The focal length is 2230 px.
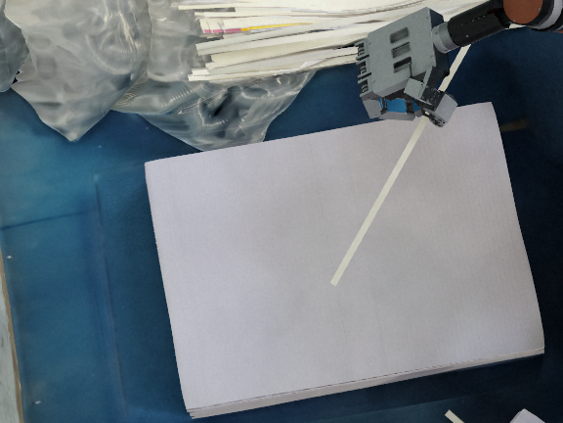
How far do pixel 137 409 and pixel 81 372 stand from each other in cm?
10.8

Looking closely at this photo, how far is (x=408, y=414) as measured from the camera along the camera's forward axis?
3.473 m

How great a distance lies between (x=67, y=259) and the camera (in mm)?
3573

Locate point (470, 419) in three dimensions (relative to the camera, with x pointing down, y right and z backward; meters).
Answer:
(0.323, 0.294, -3.466)

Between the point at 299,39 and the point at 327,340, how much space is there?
1.622 ft

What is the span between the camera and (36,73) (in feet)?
11.833

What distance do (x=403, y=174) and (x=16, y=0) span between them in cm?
66.6

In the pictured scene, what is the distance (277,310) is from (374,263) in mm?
168

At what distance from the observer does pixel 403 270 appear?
3.446 metres

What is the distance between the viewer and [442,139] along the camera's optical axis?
11.513 ft

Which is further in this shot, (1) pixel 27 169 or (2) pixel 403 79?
(1) pixel 27 169

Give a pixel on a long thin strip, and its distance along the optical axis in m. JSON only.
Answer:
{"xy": [335, 281], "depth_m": 3.313}

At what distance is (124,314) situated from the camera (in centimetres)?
354.3

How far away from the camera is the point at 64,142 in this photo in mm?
3627

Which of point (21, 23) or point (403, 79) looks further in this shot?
point (21, 23)

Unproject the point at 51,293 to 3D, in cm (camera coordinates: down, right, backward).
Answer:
(13.0, -36.7, -355.9)

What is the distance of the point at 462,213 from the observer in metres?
3.471
